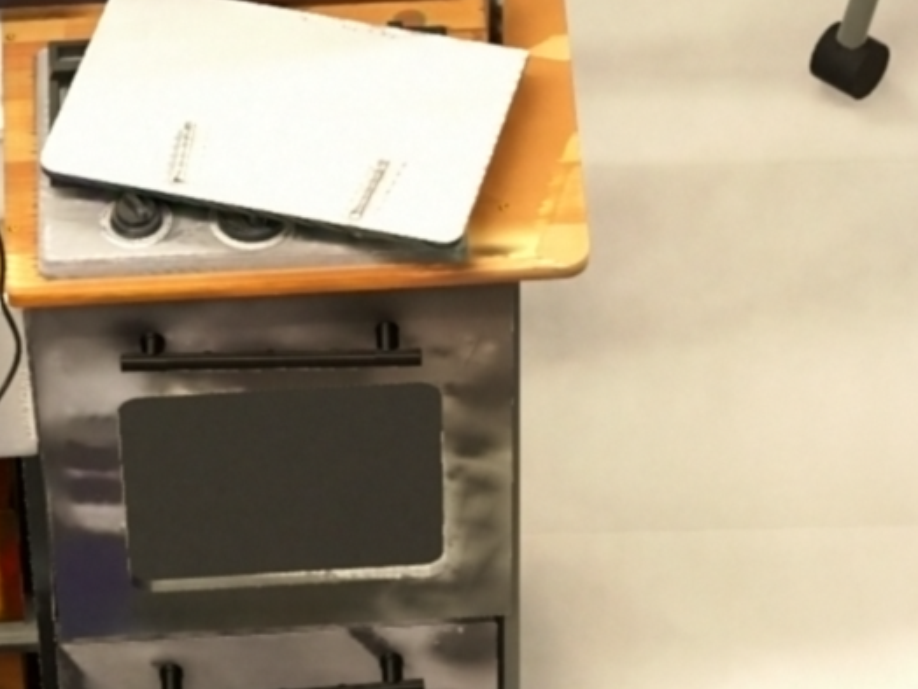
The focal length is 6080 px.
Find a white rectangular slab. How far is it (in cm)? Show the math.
Pixel: (125, 114)
Edge pixels: (75, 76), (495, 152)
Apparent span = sqrt((495 - 75)**2 + (152 - 76)**2) = 427 px
Physical span ~ 29.7 cm
Depth = focal length * physical span / apparent span = 6080 * 29.7 / 427 = 422.9 cm
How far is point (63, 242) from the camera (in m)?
4.12
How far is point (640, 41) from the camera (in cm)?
507.7
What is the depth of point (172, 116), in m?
4.15
